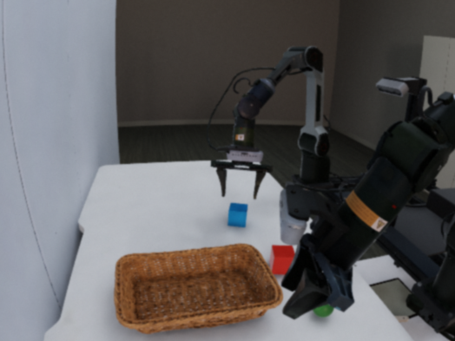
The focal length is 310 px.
Could you tell me how long the brown wicker basket at column 128, row 299 is in the real world? In centimeters, please.
30.0

Let me know the depth of the brown wicker basket at column 128, row 299. In centimeters, please.
54.8

